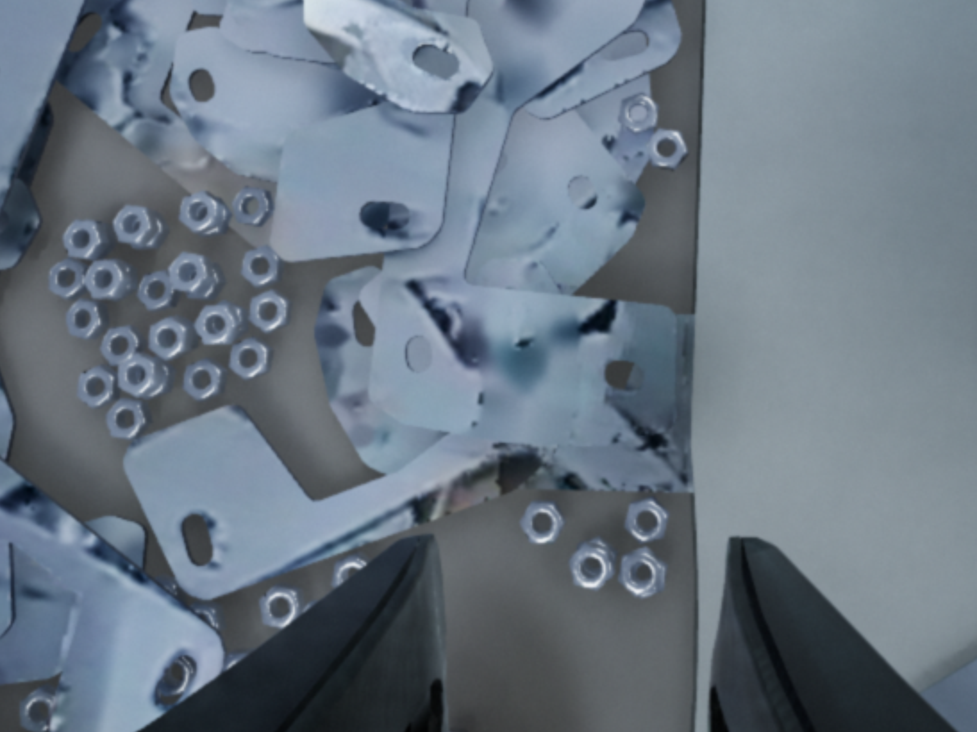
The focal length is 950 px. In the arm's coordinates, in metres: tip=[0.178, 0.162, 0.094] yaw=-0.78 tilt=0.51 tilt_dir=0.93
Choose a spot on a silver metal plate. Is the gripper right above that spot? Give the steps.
Silver metal plate: pixel (172, 461)
Spot straight below the gripper: (636, 491)
Offset right in the image ≈ -0.083 m
Offset up in the image ≈ 0.005 m
Image right, in the arm's axes = (cos(yaw), sin(yaw)) = (cos(-0.78), sin(-0.78)) = (0.711, -0.703)
Image up, in the arm's axes = (-sin(yaw), cos(yaw)) = (0.703, 0.711)
Move = offset right * image right + offset up * image up = -0.083 * (0.711, -0.703) + 0.005 * (0.703, 0.711) = (-0.055, 0.062) m
New position = tip + move = (0.178, 0.162) + (-0.055, 0.062) = (0.123, 0.224) m
Distance to move = sqrt((-0.055)^2 + 0.062^2) = 0.083 m
Lined up (within 0.02 m)? 0.083 >= 0.02, so no
